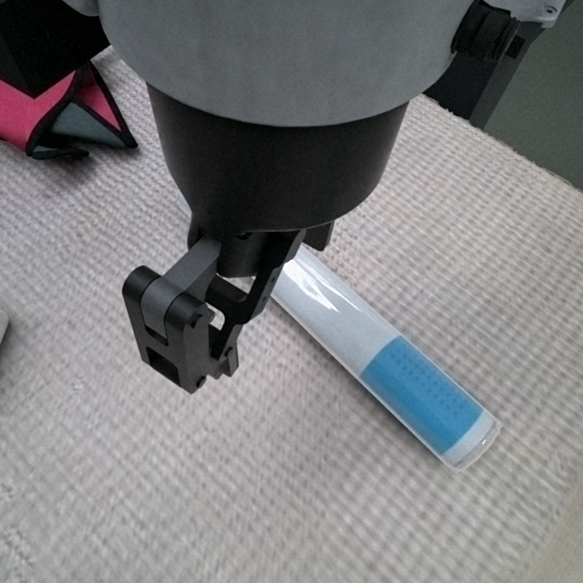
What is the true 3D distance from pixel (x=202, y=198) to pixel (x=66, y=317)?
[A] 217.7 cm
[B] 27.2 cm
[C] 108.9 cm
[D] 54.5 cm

[B] 27.2 cm

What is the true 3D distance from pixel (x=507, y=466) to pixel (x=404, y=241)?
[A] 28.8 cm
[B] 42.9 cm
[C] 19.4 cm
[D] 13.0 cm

[C] 19.4 cm

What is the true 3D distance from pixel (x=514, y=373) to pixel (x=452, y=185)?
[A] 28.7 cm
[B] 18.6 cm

[B] 18.6 cm

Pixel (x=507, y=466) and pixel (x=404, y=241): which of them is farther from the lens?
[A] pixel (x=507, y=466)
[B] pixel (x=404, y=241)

[B] pixel (x=404, y=241)

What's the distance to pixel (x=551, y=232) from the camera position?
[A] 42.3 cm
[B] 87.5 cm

[A] 42.3 cm

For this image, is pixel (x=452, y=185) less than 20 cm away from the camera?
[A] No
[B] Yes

[A] No

